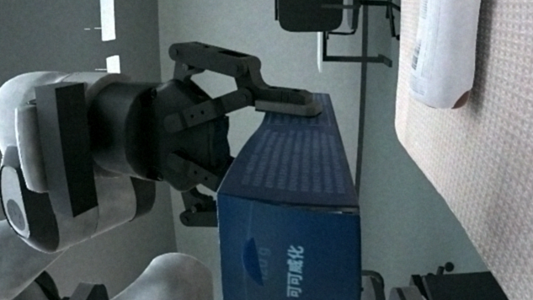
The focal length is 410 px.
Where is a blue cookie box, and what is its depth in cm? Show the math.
Position in the image: (301, 256)
Opposite edges: (217, 216), (359, 208)
Span in pixels = √((359 - 217)² + (216 - 208)²) = 142 px
Physical span ≈ 4.8 cm
Depth = focal length · physical span / span in pixels = 410 · 4.8 / 142 = 13.9 cm
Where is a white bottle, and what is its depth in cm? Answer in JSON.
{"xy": [440, 85], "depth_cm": 34.6}
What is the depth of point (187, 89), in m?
0.278
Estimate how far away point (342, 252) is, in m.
0.130
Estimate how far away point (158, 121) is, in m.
0.291
